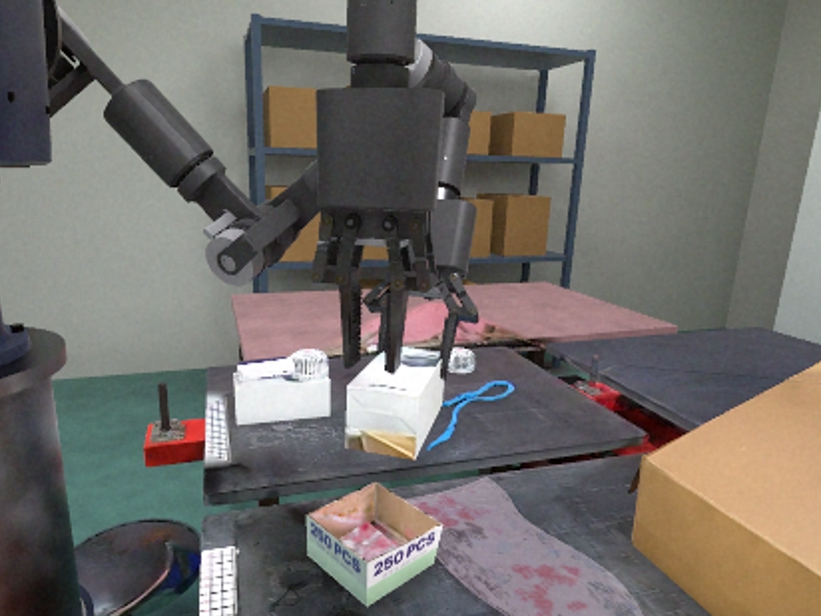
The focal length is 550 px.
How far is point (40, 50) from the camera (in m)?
0.455
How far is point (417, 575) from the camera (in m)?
0.534
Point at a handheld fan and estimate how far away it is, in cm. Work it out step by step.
Pixel: (317, 361)
Opposite edges: (237, 364), (328, 364)
Size in the image = 328 - 237 = 91 px
True size: about 13.8 cm
Depth = focal length * true size / size in the image = 550 * 13.8 / 91 = 83.4 cm
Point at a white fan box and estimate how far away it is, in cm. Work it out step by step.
Pixel: (313, 399)
Opposite edges: (235, 398), (330, 398)
Size in the image = 330 - 235 = 95 px
True size: about 14.3 cm
Depth = focal length * true size / size in the image = 550 * 14.3 / 95 = 82.8 cm
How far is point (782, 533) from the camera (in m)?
0.437
